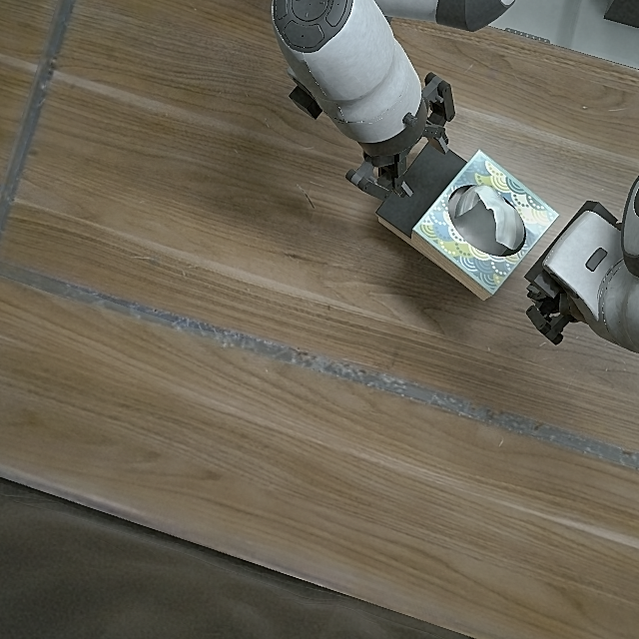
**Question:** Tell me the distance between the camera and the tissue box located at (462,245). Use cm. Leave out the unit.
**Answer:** 113

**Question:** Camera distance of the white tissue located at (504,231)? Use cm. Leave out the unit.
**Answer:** 111

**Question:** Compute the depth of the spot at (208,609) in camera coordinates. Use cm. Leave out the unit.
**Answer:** 109

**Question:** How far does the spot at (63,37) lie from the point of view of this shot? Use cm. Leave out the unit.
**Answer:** 140

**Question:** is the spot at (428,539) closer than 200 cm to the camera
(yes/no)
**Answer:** Yes.

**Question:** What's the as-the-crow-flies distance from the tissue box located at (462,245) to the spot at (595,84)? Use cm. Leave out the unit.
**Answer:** 36

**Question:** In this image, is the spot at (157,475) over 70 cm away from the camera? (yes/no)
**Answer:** Yes.

